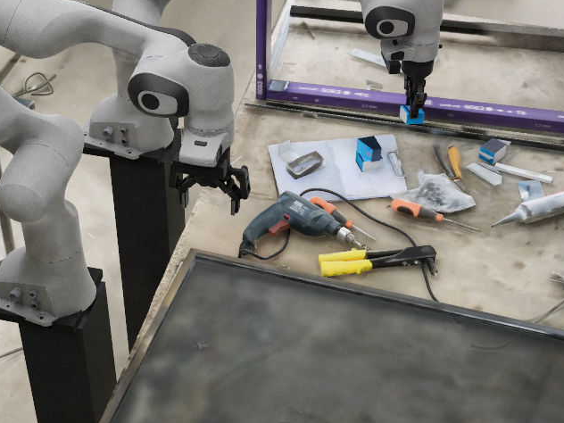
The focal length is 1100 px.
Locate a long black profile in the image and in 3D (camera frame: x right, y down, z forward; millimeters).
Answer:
(526,41), at (674, -468, 3024)

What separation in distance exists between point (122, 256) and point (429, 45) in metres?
0.977

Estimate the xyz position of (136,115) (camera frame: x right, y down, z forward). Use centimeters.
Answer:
(-34.2, -22.5, 257.3)

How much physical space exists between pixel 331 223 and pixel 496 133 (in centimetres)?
57.2

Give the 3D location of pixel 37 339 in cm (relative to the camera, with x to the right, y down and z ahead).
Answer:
(-50.7, 26.5, 226.7)

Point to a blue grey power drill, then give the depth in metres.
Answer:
(312,226), 2.394 metres

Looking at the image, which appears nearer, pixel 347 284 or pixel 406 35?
pixel 347 284

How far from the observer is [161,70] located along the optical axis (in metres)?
1.822

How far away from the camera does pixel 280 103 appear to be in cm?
279.1

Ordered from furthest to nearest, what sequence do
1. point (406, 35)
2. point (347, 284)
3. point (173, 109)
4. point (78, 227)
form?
point (406, 35), point (347, 284), point (78, 227), point (173, 109)

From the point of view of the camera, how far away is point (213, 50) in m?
1.824

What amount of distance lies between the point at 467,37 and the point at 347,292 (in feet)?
3.499

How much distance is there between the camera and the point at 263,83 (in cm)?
279.4

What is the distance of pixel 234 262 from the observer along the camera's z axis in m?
2.331

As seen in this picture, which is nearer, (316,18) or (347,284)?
(347,284)

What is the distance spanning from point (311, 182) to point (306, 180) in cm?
1.2

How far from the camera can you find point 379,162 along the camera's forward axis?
259.0cm

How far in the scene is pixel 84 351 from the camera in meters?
2.257

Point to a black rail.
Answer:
[496, 134]

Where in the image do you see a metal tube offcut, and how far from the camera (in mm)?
(306, 157), 2606 mm

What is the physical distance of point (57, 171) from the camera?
1998 millimetres

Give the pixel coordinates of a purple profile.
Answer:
(286,90)
